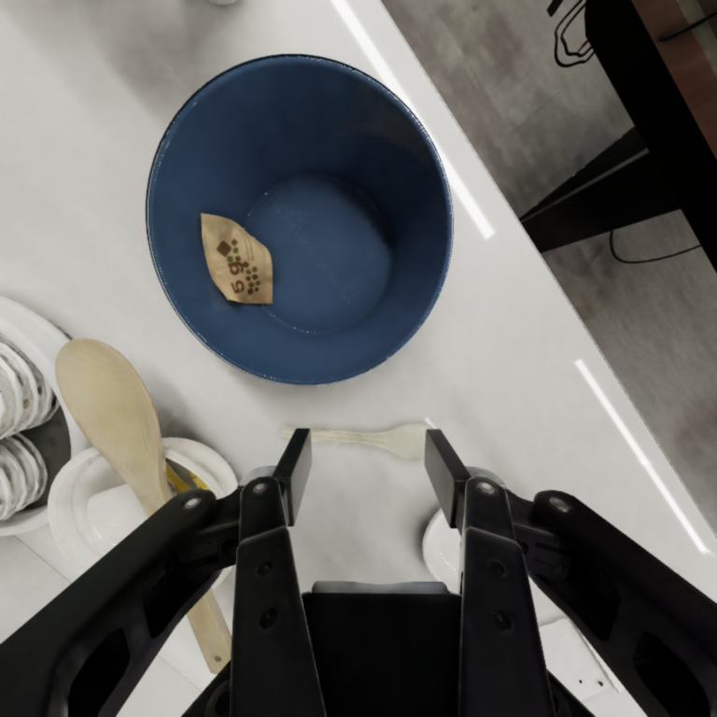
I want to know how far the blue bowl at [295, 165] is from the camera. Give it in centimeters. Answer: That's 17.8 cm.
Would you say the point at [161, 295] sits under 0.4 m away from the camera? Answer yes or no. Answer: Yes.
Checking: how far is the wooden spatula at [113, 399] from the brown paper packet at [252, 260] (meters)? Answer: Best guess: 0.136 m.
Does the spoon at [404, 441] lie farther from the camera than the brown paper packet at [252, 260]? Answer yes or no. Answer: Yes.
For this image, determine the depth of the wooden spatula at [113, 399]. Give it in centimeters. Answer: Roughly 16.9 cm from the viewpoint.
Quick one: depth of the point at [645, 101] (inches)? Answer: I'd say 12.7 in.
